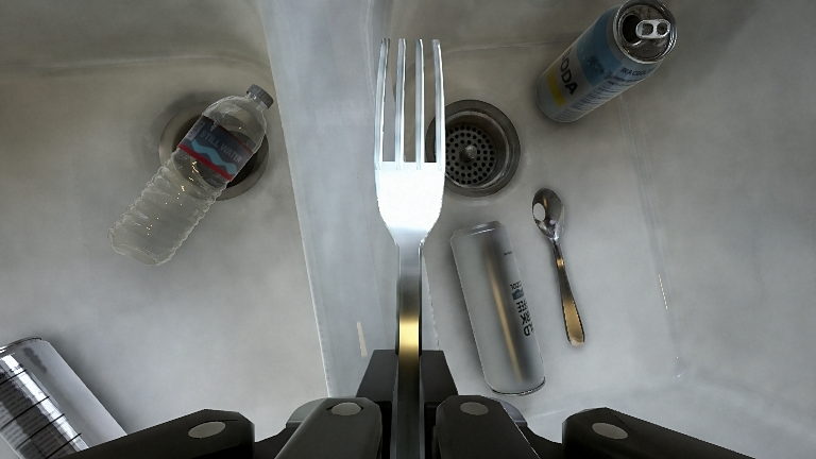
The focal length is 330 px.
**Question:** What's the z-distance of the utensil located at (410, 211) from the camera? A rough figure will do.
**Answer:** approximately 10 centimeters

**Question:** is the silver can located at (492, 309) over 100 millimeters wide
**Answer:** no

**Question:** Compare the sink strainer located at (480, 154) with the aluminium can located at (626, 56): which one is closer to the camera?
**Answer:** the aluminium can

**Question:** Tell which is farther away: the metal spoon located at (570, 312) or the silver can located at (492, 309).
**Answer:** the metal spoon

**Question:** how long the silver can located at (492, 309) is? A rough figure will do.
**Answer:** approximately 16 centimeters

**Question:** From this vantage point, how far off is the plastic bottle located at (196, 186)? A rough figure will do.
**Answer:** approximately 32 centimeters

